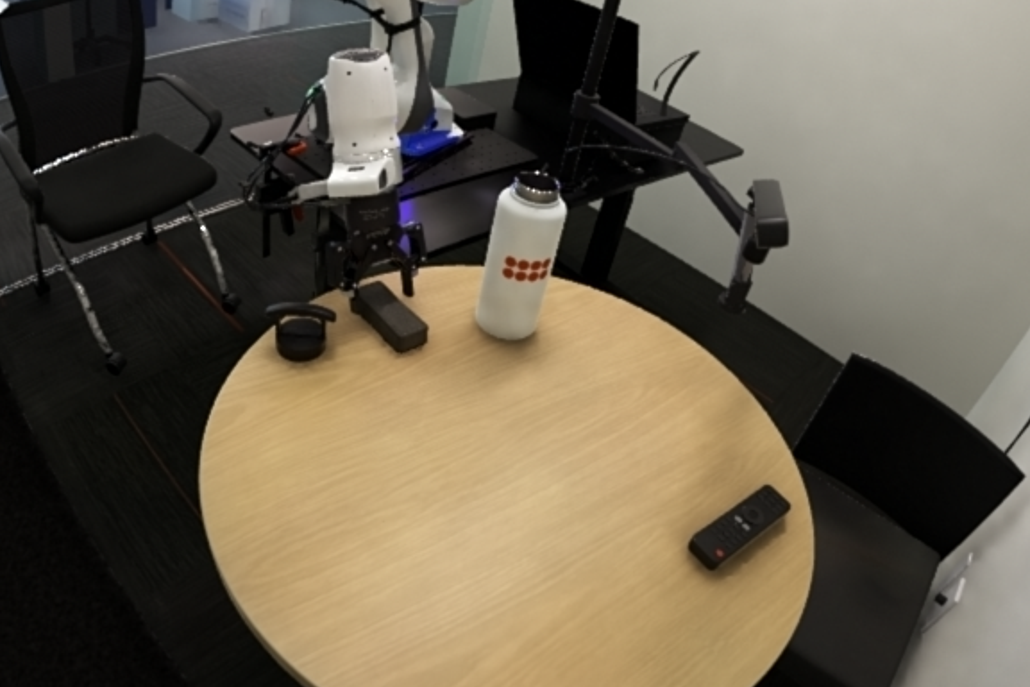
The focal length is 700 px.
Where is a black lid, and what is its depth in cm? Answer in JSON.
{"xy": [290, 346], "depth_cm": 84.9}
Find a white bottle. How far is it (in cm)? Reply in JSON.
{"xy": [526, 251], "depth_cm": 88.5}
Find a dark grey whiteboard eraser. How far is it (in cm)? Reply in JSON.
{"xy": [392, 326], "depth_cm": 91.0}
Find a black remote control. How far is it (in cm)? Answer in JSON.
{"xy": [755, 521], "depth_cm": 80.3}
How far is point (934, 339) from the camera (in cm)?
216.6
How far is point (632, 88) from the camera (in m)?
1.348
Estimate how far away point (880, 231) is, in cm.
214.1
